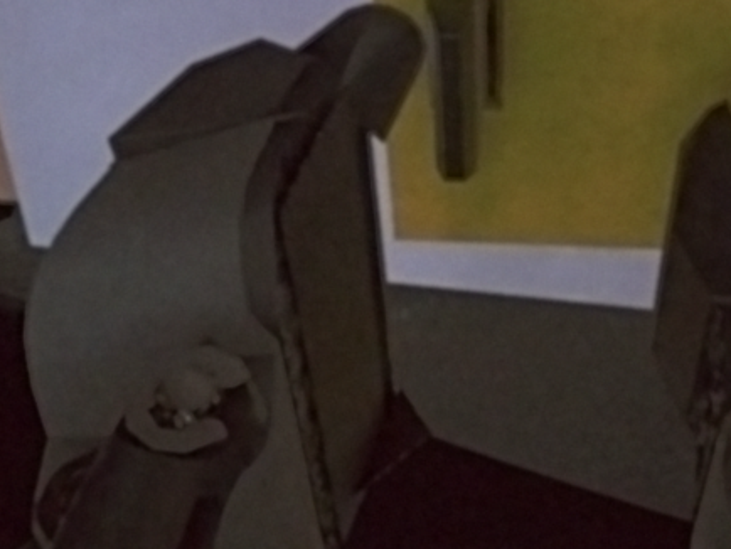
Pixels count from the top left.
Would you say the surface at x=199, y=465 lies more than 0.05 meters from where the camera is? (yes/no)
Yes
